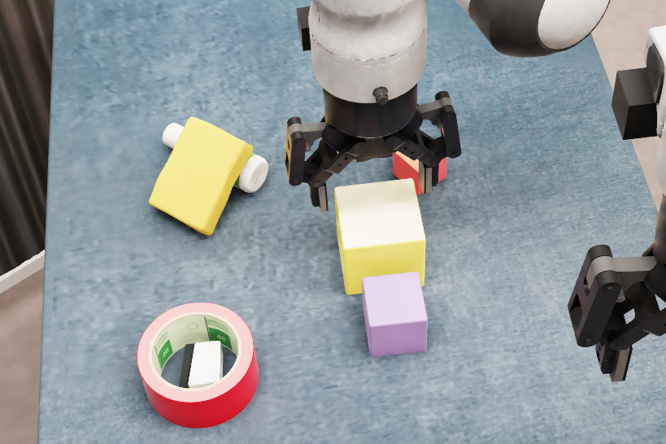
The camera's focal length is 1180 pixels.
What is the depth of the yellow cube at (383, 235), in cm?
104.4
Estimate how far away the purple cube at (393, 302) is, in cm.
104.7
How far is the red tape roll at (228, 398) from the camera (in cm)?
103.8
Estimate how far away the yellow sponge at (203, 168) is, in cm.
114.4
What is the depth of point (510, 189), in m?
1.15
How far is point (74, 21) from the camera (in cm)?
136.3
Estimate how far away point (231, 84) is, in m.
1.27
